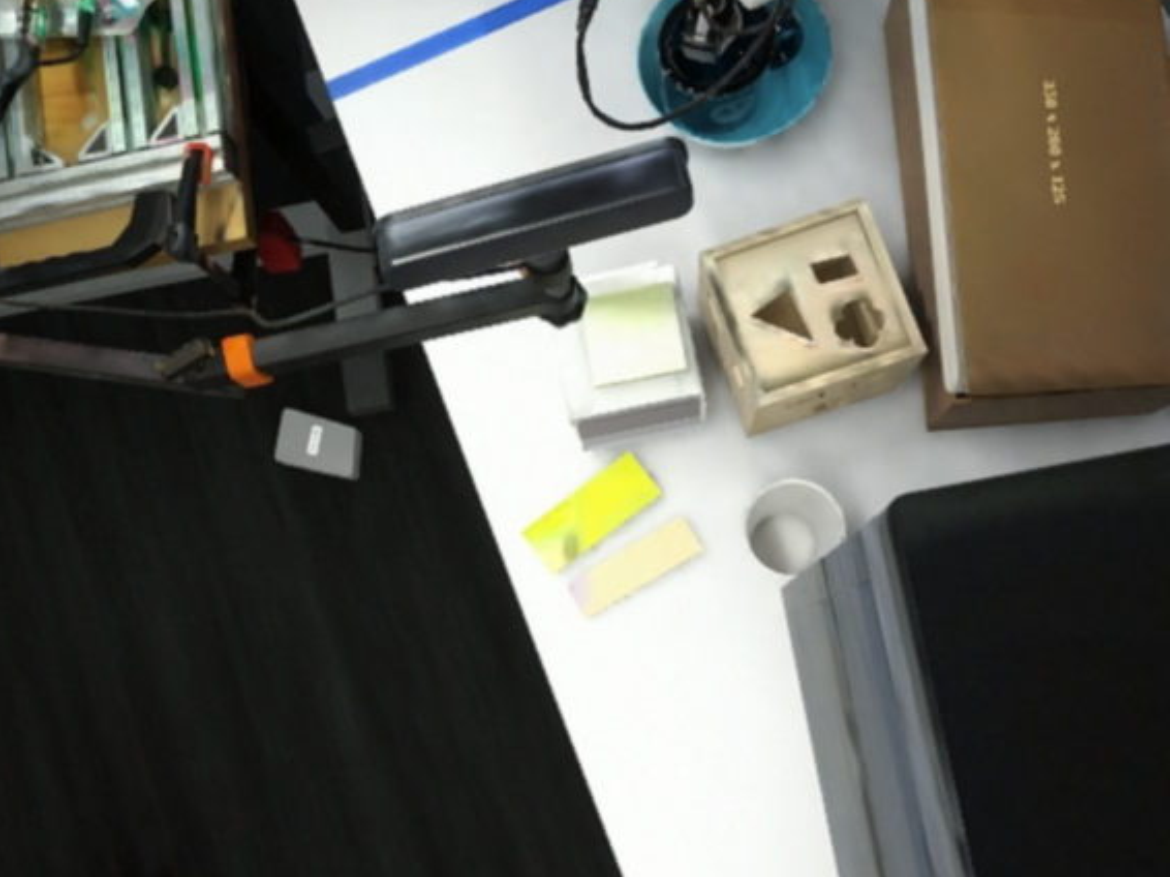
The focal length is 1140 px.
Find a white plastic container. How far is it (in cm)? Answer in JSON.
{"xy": [681, 402], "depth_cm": 95.1}
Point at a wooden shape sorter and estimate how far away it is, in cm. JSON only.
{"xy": [786, 354], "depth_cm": 93.9}
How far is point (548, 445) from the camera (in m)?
1.097
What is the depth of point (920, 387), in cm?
104.9
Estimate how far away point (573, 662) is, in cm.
106.8
